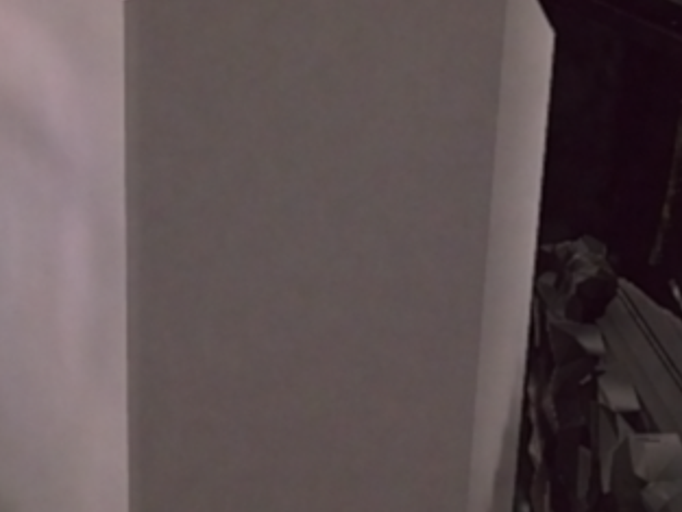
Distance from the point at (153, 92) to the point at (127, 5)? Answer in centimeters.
roughly 0.3 cm
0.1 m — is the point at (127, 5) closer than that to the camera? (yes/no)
yes
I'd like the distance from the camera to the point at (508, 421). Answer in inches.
roughly 3.5 in
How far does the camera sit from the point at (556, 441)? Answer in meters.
roughly 0.092 m
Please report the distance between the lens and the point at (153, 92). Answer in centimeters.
roughly 6.9 cm
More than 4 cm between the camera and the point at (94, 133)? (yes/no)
yes
